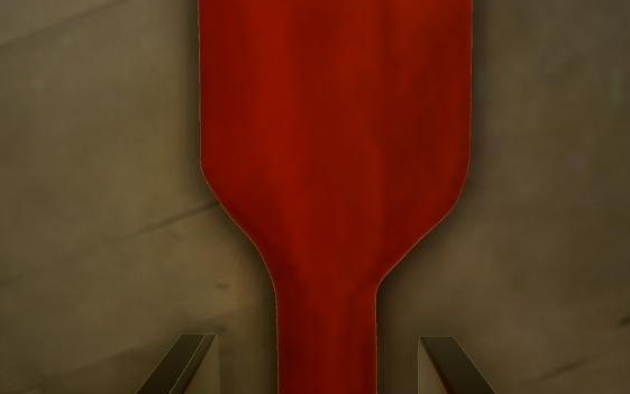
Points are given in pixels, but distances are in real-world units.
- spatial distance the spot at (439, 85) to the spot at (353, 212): 3.1 cm.
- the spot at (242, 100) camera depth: 11.7 cm.
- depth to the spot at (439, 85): 11.7 cm.
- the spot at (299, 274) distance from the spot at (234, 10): 5.4 cm.
